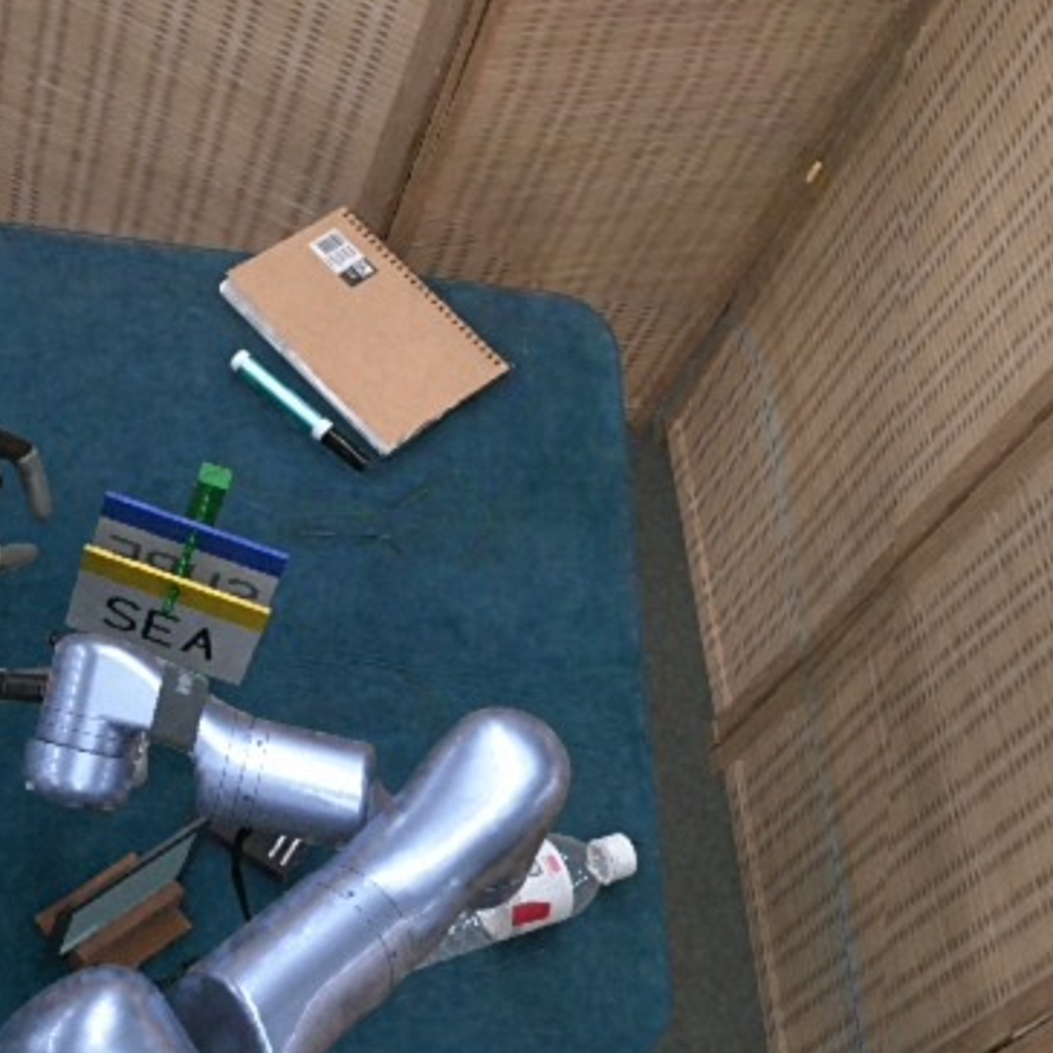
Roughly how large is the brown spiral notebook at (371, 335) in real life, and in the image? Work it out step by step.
Real size ≈ 20.8 cm
Edges: (279, 243), (446, 410)
Size in the image = sqrt((446 - 279)^2 + (410 - 243)^2) = 236 px
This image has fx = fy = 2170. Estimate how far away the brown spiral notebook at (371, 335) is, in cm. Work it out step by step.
Depth = focal length * real size / size in the image = 2170 * 20.8 / 236 = 191.3 cm
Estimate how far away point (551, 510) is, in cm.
179.1
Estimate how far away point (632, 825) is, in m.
1.661
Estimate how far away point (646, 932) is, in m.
1.619
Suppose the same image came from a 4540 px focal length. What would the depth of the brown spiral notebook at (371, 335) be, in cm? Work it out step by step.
Depth = focal length * real size / size in the image = 4540 * 20.8 / 236 = 400.1 cm
